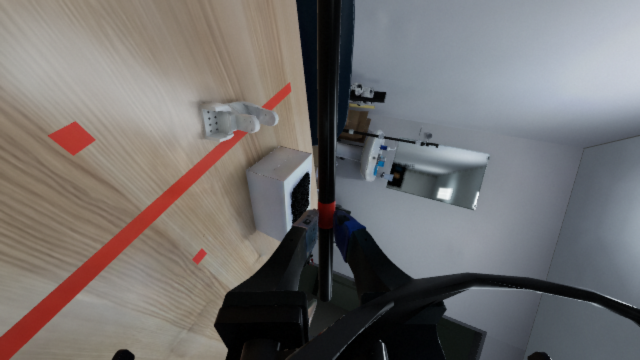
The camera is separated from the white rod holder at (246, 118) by 11.0 inches.
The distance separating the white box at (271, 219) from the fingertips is 11.0 inches.
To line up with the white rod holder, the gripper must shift left.
